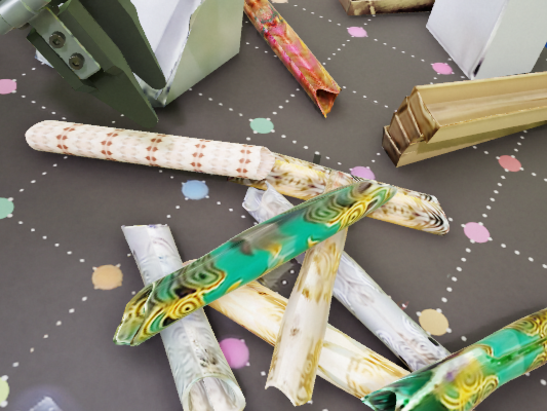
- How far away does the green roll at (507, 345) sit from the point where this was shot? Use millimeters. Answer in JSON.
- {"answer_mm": 247}
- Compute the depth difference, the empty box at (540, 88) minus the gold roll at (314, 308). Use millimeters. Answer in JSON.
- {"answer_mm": 147}
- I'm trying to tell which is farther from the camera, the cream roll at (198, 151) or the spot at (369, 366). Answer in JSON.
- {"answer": "cream roll at (198, 151)"}
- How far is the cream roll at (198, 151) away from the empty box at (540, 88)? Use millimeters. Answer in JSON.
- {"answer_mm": 226}
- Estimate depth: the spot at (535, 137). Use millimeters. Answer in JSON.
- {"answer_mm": 396}
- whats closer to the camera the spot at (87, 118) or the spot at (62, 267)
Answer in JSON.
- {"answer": "spot at (62, 267)"}
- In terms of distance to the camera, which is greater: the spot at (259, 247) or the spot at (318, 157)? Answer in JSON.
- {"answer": "spot at (318, 157)"}
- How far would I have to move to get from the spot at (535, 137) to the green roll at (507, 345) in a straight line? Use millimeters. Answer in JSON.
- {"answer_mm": 195}
